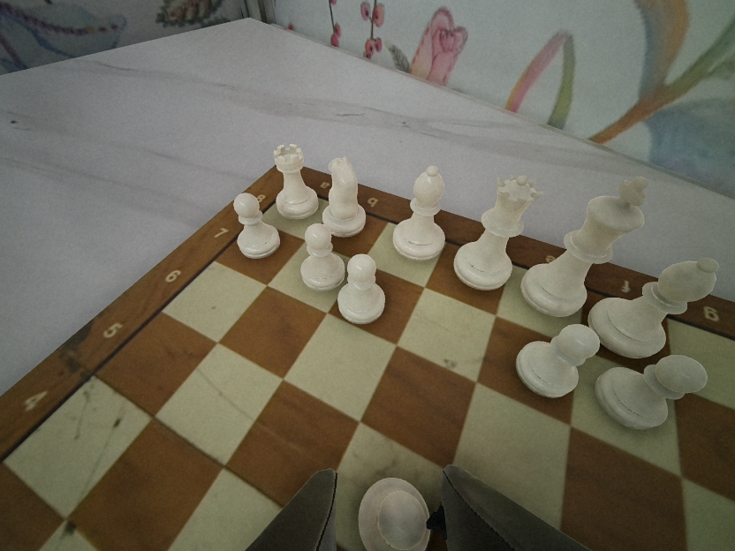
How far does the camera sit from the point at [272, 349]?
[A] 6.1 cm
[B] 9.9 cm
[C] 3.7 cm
B
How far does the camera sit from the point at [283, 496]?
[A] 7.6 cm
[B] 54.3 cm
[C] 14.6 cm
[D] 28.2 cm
A
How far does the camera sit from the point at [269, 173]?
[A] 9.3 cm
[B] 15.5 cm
B
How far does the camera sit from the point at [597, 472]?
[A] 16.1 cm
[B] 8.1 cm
B
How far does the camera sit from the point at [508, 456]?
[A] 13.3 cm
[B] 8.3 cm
B
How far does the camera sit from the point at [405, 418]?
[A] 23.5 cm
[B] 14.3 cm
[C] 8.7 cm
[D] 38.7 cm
C
